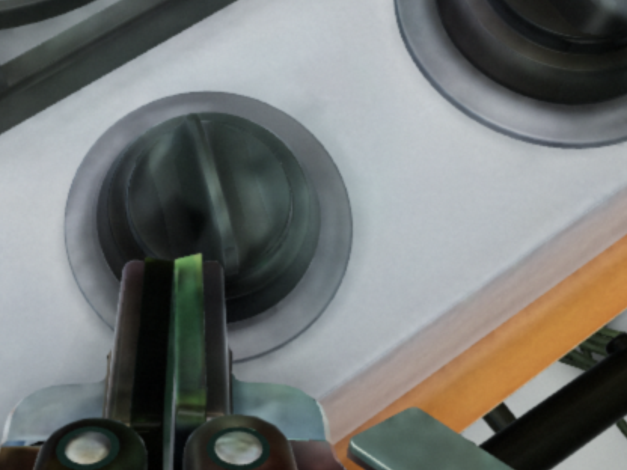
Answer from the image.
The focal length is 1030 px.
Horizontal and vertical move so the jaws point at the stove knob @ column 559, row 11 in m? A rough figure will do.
right 0.07 and up 0.03
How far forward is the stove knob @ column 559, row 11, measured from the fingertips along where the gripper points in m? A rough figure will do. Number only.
0.04
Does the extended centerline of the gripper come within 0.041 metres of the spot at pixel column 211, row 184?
Yes
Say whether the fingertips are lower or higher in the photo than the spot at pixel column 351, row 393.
Higher
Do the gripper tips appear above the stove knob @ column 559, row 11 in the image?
No
